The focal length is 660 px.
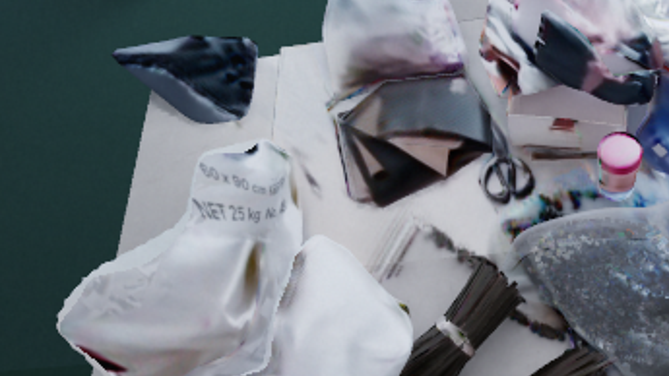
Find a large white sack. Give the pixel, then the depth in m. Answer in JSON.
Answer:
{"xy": [334, 375], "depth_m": 1.150}

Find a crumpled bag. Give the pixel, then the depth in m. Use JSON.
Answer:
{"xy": [402, 28], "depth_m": 1.531}

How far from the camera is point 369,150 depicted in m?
1.482

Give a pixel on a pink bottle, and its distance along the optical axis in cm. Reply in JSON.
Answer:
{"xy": [619, 146], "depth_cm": 115.5}

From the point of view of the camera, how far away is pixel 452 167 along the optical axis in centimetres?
140.1

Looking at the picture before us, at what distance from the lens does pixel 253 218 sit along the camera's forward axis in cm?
130.1

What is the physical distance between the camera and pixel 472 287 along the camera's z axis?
1.203m

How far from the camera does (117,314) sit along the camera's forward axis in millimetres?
1246

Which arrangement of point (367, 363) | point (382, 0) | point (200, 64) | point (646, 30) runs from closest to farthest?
point (367, 363) → point (646, 30) → point (382, 0) → point (200, 64)

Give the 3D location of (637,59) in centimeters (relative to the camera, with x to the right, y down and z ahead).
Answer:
(60.7, -25.8, 124.3)

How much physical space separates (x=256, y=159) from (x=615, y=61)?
29.60 inches

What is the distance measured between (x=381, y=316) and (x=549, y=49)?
61.8 centimetres

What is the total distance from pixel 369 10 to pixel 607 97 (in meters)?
0.622

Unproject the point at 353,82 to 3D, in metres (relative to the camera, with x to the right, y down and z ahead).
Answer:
(0.048, -0.255, 1.572)

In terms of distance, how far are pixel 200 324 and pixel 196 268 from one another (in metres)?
0.100

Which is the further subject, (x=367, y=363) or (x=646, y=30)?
(x=646, y=30)

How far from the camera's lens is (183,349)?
1204 mm

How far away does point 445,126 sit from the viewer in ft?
4.714

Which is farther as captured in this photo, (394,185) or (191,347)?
(394,185)

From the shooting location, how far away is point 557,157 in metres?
1.328
